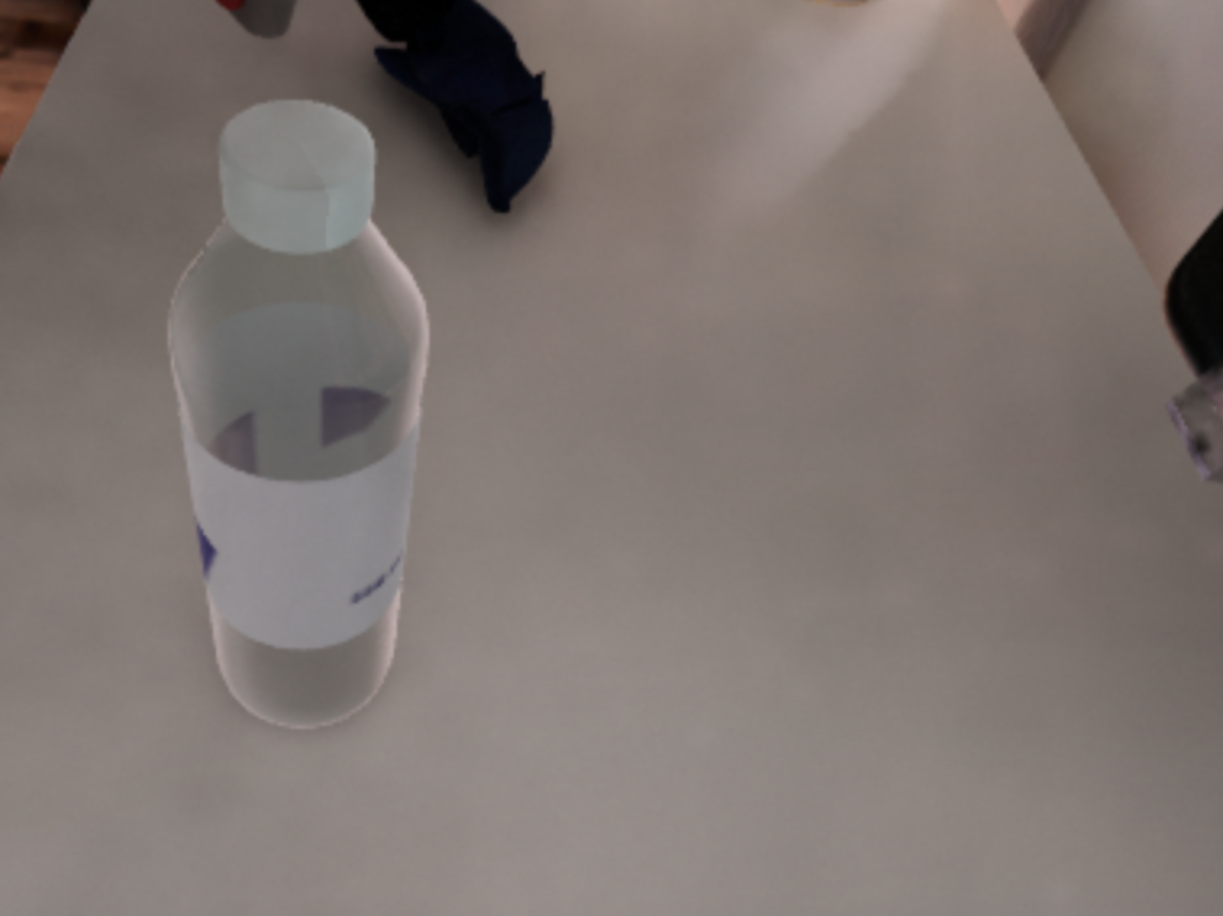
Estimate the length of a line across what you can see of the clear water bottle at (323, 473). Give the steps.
True size ≈ 5.6 cm
Edge pixels: (187, 470), (412, 475)
Apparent size = √((412 − 187)² + (475 − 470)²) = 225 px
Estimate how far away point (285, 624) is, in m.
0.299
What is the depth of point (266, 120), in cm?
21.4
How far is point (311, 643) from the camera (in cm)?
30.8
